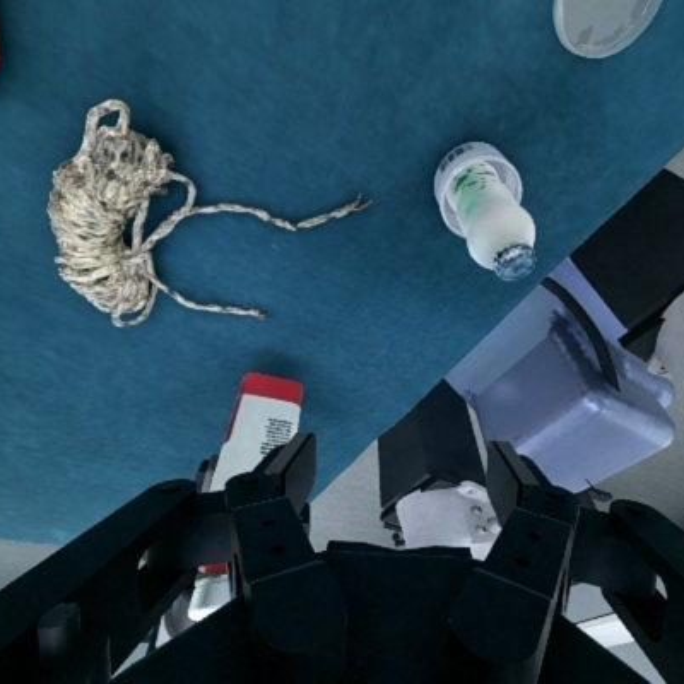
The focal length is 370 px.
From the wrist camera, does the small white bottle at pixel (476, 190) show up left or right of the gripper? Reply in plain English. The side of the gripper that the small white bottle at pixel (476, 190) is on is the right.
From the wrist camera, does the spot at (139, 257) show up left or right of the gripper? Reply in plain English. The side of the gripper that the spot at (139, 257) is on is the left.
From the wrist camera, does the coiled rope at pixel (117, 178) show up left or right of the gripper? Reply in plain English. The side of the gripper that the coiled rope at pixel (117, 178) is on is the left.
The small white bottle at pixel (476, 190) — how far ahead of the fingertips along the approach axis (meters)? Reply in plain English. The small white bottle at pixel (476, 190) lies ahead of the gripper tips, along the gripper axis, by 0.099 m.
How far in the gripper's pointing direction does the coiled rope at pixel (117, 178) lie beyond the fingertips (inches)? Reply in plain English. The along-axis distance from the fingertips to the coiled rope at pixel (117, 178) works out to 3.7 in.
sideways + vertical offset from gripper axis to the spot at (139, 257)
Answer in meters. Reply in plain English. Aligning the claw with the spot at (139, 257) in the gripper frame takes 0.193 m left and 0.093 m up.
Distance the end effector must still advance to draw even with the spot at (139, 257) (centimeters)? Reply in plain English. The approach-axis offset between the TCP and the spot at (139, 257) is 13.2 cm.
